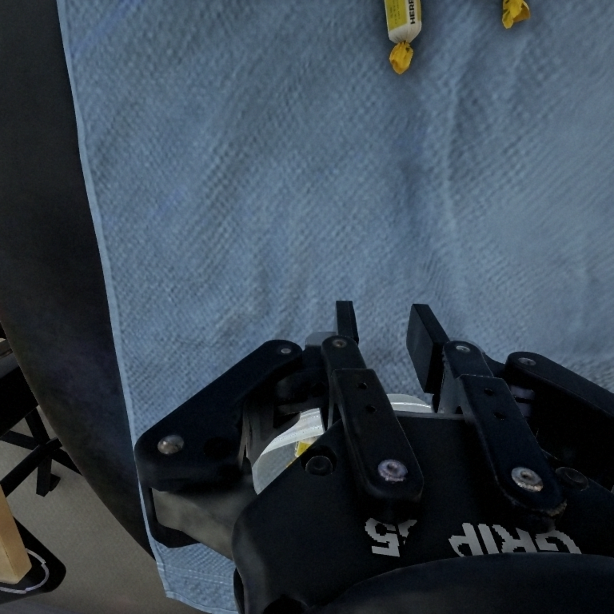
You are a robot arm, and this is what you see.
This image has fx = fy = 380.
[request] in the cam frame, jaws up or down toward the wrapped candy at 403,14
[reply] up
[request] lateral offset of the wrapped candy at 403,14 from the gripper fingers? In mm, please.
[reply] 11 millimeters right
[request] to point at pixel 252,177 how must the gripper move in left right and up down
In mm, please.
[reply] 69 millimeters left, then 54 millimeters up
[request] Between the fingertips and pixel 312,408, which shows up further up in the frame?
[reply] the fingertips
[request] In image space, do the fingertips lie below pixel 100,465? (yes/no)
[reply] no
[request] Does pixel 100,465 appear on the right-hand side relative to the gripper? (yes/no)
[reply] no
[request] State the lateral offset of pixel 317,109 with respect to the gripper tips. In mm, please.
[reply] 29 millimeters left
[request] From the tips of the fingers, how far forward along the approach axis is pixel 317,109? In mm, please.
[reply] 86 millimeters
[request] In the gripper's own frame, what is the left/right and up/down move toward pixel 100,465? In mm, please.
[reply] 233 millimeters left, then 210 millimeters down
